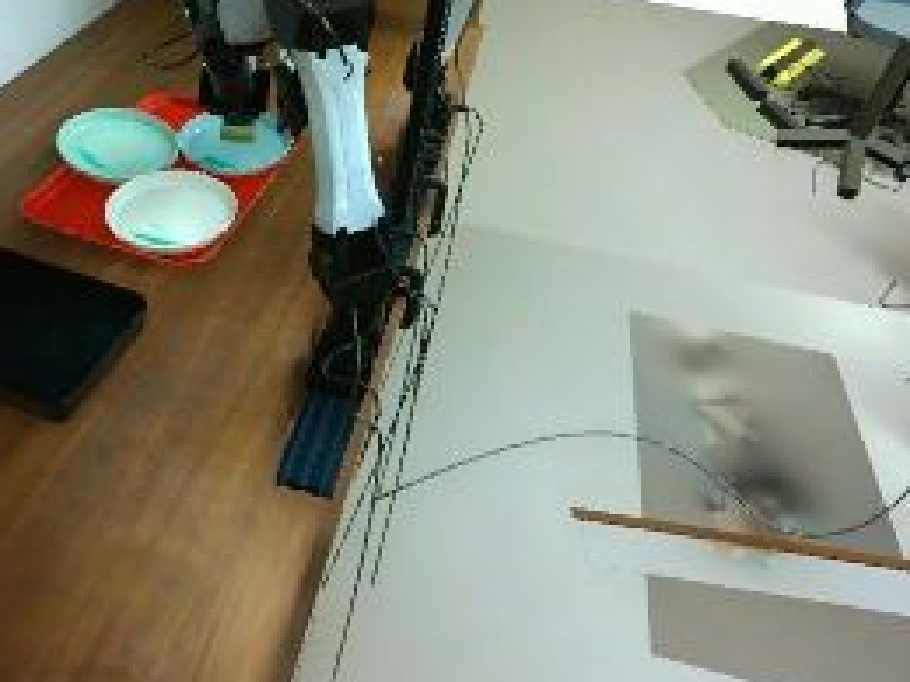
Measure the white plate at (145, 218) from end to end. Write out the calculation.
Physical size: about 18.3 cm
Edges: (105, 213), (233, 213)
Size in pixels = 233 - 105 = 128 px
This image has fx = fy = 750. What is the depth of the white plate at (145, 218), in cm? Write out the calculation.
Distance = focal length * physical size / size in pixels = 750 * 18.3 / 128 = 107.2 cm
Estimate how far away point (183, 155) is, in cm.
122.5
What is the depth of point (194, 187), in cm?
115.4
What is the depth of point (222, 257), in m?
1.05
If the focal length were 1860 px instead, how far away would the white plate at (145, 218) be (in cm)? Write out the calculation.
Distance = focal length * physical size / size in pixels = 1860 * 18.3 / 128 = 265.9 cm
